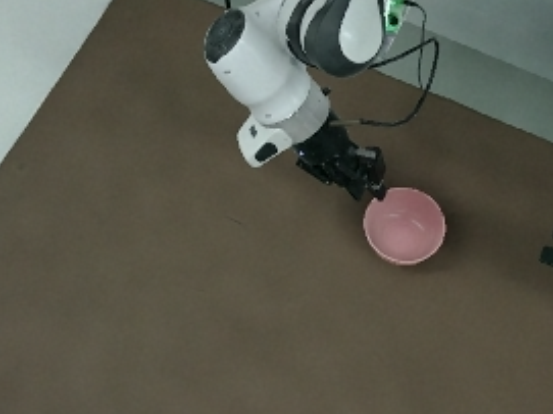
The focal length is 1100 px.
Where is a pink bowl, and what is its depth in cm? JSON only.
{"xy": [417, 225], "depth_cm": 165.6}
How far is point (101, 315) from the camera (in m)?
1.57
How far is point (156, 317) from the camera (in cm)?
157.7
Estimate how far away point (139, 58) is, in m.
1.77
